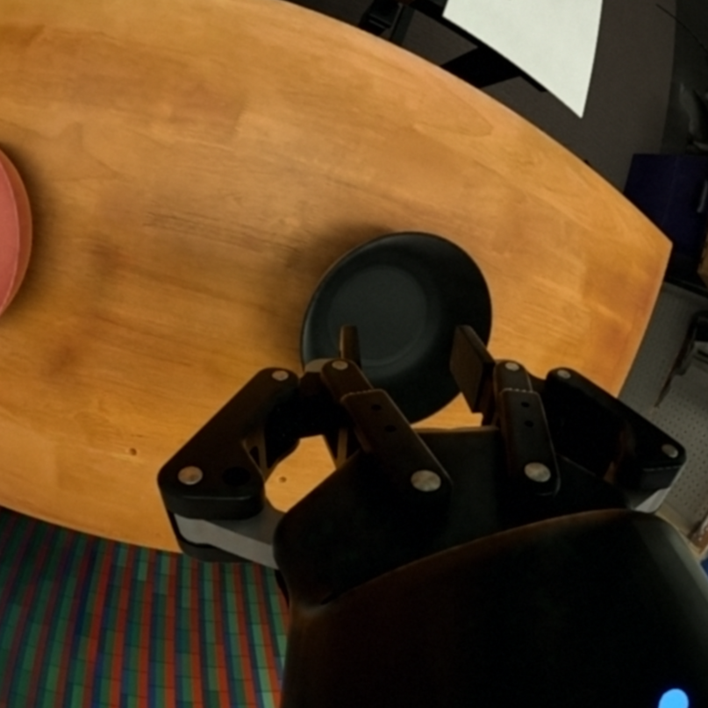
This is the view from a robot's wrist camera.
[INFO] pixel x=442, y=92 depth: 29.9 cm
[INFO] pixel x=497, y=203 depth value: 36.0 cm
[INFO] pixel x=39, y=156 vs pixel x=619, y=507 closest: Pixel x=619, y=507
[INFO] pixel x=39, y=95 observed depth: 19.6 cm
[INFO] viewer distance to pixel x=233, y=631: 53.5 cm
[INFO] pixel x=352, y=581 depth from viewpoint: 6.1 cm
[INFO] range pixel x=39, y=95 to pixel x=352, y=581: 37.7 cm
[INFO] Distance (pixel x=233, y=631, pixel x=39, y=156): 70.6 cm
